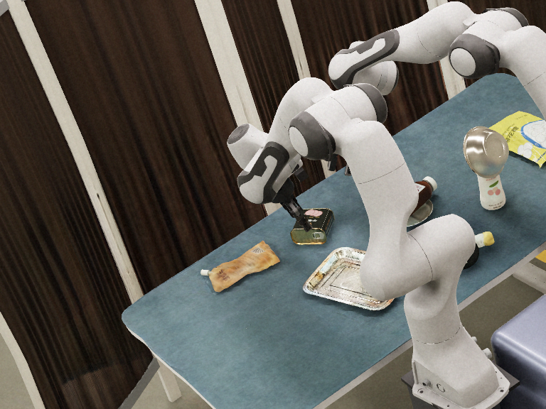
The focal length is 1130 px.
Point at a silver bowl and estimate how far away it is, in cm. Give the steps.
Pixel: (481, 157)
Edges: (463, 143), (506, 161)
Size in the image = sqrt((506 - 463)^2 + (161 - 143)^2) = 47 px
Physical size: about 11.5 cm
Distance = focal length * physical size / size in the image = 1130 * 11.5 / 47 = 276.5 cm
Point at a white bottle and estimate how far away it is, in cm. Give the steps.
Pixel: (491, 200)
Edges: (480, 193), (503, 190)
Size in the image = sqrt((503 - 480)^2 + (193 - 190)^2) = 23 px
Physical size: about 6.0 cm
Distance = focal length * physical size / size in the image = 1130 * 6.0 / 23 = 294.8 cm
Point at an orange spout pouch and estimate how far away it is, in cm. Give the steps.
Pixel: (252, 260)
Edges: (212, 282), (272, 250)
Size in the image = sqrt((272 - 212)^2 + (282 - 250)^2) = 68 px
Physical size: about 18.3 cm
Distance = focal length * physical size / size in the image = 1130 * 18.3 / 68 = 304.1 cm
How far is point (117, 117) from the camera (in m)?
3.17
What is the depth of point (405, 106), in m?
3.69
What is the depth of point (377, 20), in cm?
350.1
